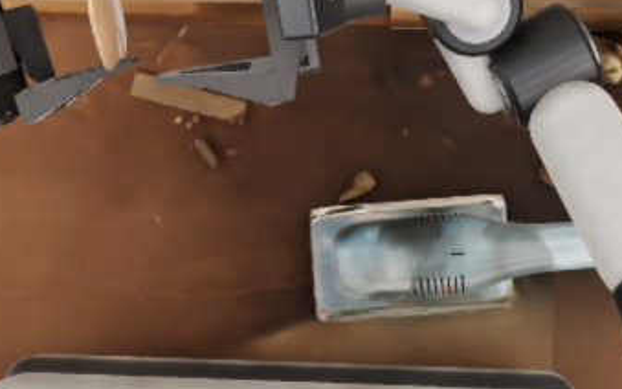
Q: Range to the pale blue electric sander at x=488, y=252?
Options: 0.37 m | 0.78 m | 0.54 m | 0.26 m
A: 0.78 m
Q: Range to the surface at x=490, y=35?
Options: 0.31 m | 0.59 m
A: 0.59 m
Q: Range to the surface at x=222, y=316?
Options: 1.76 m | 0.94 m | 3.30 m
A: 0.94 m
